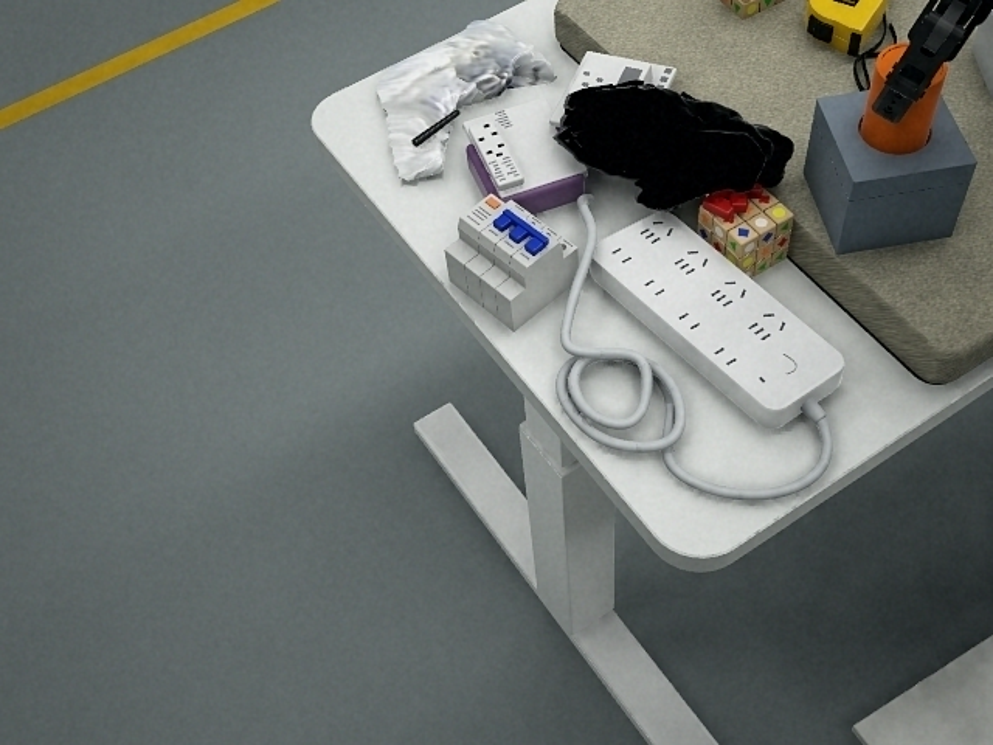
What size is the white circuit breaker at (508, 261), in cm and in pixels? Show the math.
Actual span ≈ 10.0 cm
Edges: (459, 222), (555, 297)
Apparent span = √((555 - 459)² + (297 - 222)²) = 122 px
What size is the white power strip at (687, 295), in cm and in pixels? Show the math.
Actual span ≈ 21.8 cm
Edges: (614, 234), (820, 406)
Apparent span = √((820 - 614)² + (406 - 234)²) = 268 px
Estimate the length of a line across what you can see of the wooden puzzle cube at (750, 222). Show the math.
Actual span ≈ 6.1 cm
Edges: (723, 255), (772, 196)
Apparent span = √((772 - 723)² + (255 - 196)²) = 77 px
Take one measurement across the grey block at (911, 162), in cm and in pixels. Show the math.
Actual span ≈ 13.2 cm
Edges: (806, 180), (972, 153)
Apparent span = √((972 - 806)² + (180 - 153)²) = 168 px
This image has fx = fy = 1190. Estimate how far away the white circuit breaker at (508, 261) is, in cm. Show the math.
Depth = focal length × actual span / apparent span = 1190 × 10.0 / 122 = 97.5 cm
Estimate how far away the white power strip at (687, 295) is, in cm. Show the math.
Depth = focal length × actual span / apparent span = 1190 × 21.8 / 268 = 96.8 cm
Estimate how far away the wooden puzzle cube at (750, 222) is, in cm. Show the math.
Depth = focal length × actual span / apparent span = 1190 × 6.1 / 77 = 94.3 cm
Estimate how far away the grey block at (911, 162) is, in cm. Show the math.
Depth = focal length × actual span / apparent span = 1190 × 13.2 / 168 = 93.5 cm
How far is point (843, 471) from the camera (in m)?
0.863
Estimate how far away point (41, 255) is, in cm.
204.1
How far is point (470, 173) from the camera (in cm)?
106.8
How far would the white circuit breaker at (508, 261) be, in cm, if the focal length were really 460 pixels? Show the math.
Depth = focal length × actual span / apparent span = 460 × 10.0 / 122 = 37.7 cm
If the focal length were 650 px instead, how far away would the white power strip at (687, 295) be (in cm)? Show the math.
Depth = focal length × actual span / apparent span = 650 × 21.8 / 268 = 52.9 cm
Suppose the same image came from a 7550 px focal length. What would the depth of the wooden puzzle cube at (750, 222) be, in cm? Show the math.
Depth = focal length × actual span / apparent span = 7550 × 6.1 / 77 = 598.1 cm
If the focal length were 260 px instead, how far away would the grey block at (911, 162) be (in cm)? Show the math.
Depth = focal length × actual span / apparent span = 260 × 13.2 / 168 = 20.4 cm
